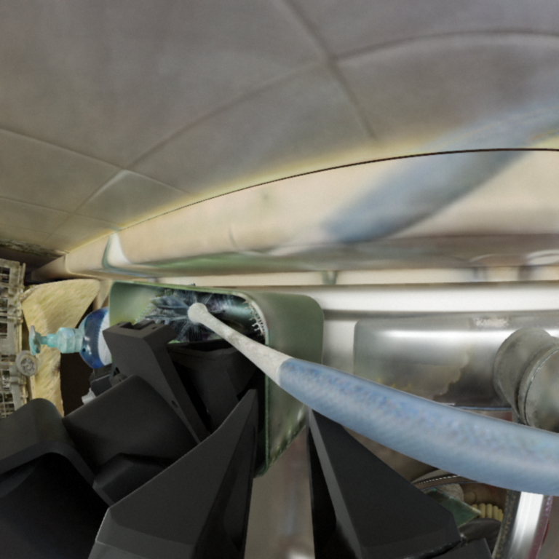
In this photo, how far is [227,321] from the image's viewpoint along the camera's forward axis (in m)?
0.219

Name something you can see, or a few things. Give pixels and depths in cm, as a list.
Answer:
- blue long handled brush [530, 450]: 2.8 cm
- dish rack [28, 362]: 23.5 cm

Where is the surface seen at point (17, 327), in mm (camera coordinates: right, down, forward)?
(-348, 64, 239)

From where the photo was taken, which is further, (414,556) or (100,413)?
(100,413)

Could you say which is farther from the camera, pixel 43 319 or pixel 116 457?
pixel 43 319

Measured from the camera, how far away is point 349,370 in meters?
0.190

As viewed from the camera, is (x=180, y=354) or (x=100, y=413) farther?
(x=180, y=354)

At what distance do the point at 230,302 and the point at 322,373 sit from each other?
0.494 ft

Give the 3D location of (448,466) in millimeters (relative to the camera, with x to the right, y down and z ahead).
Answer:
(35, 39, 39)

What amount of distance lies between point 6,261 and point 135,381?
32.0 centimetres

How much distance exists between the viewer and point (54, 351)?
286mm

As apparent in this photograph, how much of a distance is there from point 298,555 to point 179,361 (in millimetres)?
493

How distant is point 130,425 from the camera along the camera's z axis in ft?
0.287

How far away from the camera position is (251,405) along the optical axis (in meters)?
0.085

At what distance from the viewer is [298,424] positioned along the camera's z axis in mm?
148

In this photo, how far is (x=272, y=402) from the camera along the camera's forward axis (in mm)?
121

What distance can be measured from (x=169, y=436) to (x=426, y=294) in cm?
16.8

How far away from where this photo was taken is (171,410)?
0.332 feet
